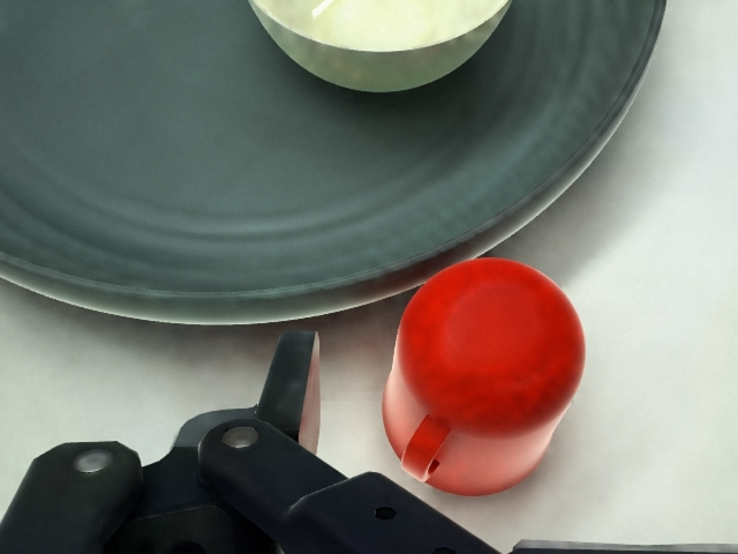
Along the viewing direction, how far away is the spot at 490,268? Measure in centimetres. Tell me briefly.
The spot at 490,268 lies at roughly 17.6 cm from the camera.

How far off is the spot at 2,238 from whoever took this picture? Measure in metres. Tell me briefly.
In this image, the depth of the spot at 2,238 is roughly 0.230 m.

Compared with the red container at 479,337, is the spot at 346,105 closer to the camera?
no

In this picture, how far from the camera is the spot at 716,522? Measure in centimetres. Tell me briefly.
The spot at 716,522 is at a depth of 21.0 cm.

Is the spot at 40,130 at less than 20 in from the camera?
yes

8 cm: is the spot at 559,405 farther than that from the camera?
yes

